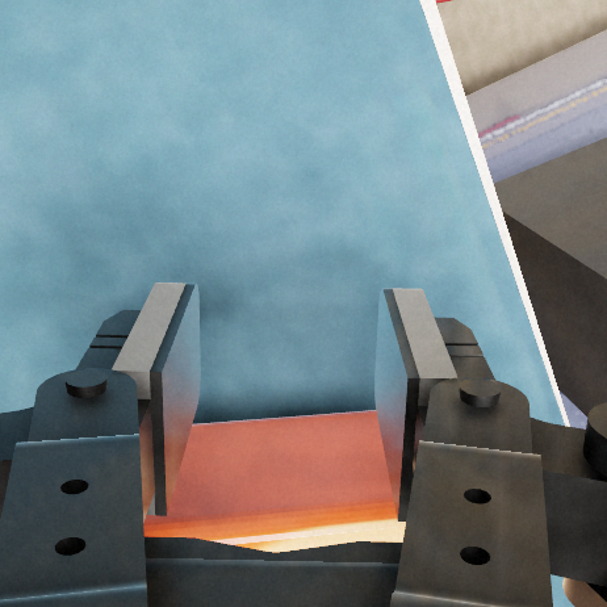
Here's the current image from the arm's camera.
camera range to pixel (393, 37)	6.9 inches
true distance pixel (116, 545) to pixel (327, 34)	4.7 inches
pixel (187, 157) camera distance	6.9 inches
